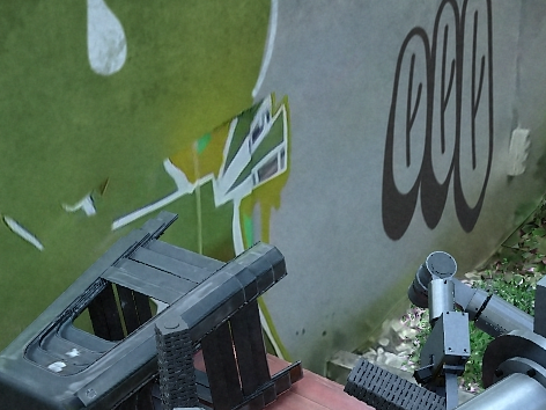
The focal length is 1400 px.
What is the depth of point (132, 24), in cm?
320.1
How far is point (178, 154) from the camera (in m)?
3.465
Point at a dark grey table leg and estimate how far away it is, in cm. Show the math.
Position in the image: (176, 342)
Opposite edges: (158, 369), (194, 365)
Apparent size = √((194 − 158)² + (369 − 365)²) = 36 px
True size ≈ 6.8 cm
Depth = focal length × true size ÷ apparent size = 1400 × 6.8 ÷ 36 = 264.4 cm
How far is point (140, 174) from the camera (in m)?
3.380
